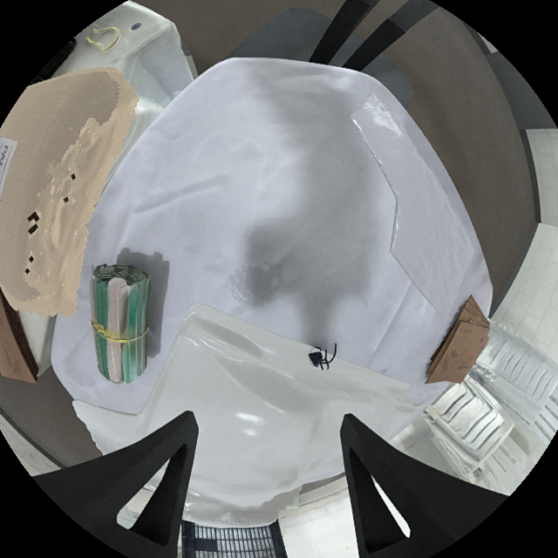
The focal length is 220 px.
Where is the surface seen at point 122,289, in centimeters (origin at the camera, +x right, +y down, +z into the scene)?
(-11.2, 0.7, 12.9)

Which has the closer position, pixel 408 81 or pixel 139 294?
pixel 139 294

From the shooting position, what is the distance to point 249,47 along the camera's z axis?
413mm

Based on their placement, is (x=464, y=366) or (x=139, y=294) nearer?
(x=139, y=294)

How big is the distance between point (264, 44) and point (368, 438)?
89.6 centimetres

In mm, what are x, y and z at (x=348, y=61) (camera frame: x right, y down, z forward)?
(191, -600, 365)

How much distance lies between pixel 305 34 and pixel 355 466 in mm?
996

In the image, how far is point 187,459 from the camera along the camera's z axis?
0.062 metres

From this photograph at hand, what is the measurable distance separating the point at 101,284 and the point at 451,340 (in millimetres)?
445

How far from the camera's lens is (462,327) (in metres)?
0.266

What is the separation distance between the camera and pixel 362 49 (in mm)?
297

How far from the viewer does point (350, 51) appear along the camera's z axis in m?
0.450

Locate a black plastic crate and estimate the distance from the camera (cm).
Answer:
(275, 526), 38.8 cm

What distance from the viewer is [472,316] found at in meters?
0.273

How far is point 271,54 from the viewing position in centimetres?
43.4

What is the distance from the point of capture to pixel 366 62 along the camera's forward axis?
336 millimetres

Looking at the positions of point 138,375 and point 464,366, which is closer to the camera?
point 138,375

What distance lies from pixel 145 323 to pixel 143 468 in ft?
0.497

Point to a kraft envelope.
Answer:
[471,344]

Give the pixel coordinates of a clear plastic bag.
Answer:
(444, 263)
